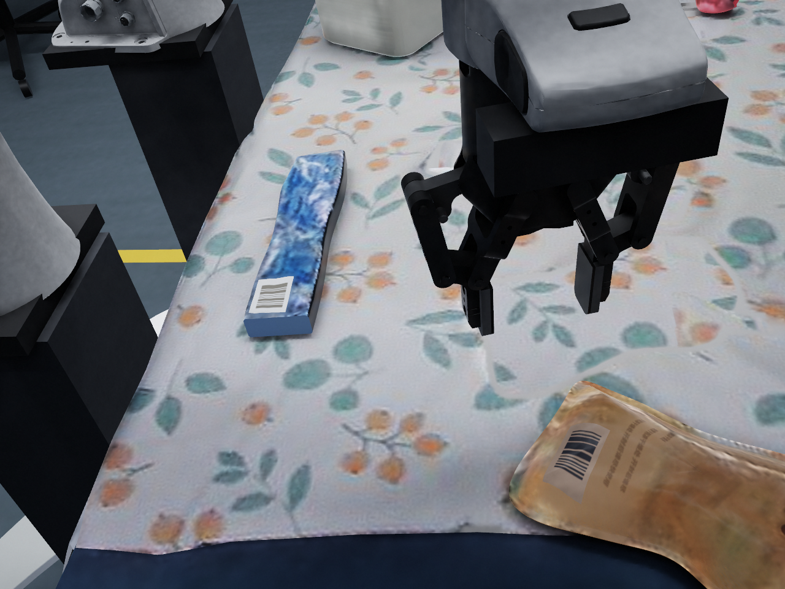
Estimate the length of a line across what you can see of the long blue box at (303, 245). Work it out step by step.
True size ~ 4.9 cm
Edges: (271, 237), (328, 251)
Apparent size = sqrt((328 - 271)**2 + (251 - 237)**2) = 59 px
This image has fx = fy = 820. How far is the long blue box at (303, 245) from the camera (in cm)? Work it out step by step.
Distance from the camera = focal length * true size / apparent size = 820 * 4.9 / 59 = 68.1 cm
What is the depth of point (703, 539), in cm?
43.3
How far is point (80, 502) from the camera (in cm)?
81.6
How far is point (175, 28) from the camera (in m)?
1.008
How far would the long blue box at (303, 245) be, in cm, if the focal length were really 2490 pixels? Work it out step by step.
Distance from the camera = focal length * true size / apparent size = 2490 * 4.9 / 59 = 206.8 cm
